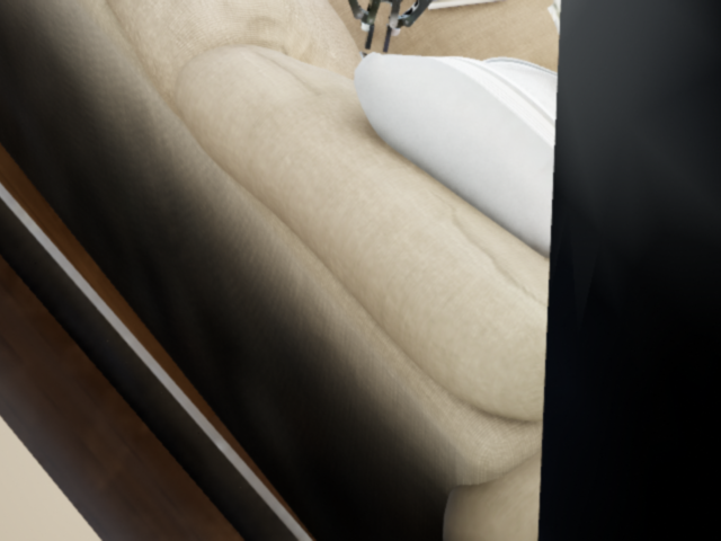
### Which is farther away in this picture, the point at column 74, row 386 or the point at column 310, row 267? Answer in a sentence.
The point at column 74, row 386 is further.

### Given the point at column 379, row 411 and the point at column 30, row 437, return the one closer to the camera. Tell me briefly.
the point at column 379, row 411

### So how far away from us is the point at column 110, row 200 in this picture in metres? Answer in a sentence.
It's 4.39 m away.

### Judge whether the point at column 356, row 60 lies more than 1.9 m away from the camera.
Yes.

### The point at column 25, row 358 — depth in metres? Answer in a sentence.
It's 4.61 m away.

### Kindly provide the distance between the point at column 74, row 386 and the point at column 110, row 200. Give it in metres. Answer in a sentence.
I'd say 0.35 m.

